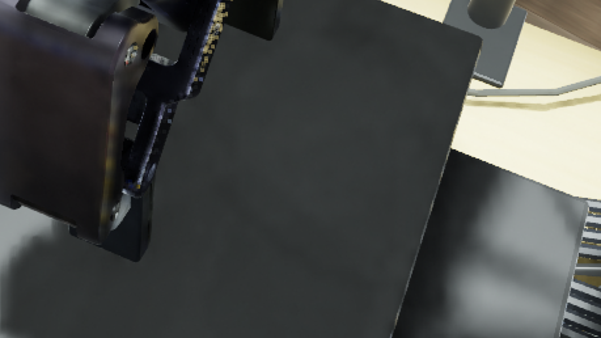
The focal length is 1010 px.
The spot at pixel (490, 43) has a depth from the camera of 61.3 cm.
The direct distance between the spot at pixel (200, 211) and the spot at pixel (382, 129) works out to 8.3 cm.
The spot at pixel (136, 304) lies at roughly 35.0 cm from the camera.
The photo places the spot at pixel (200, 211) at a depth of 37.3 cm.
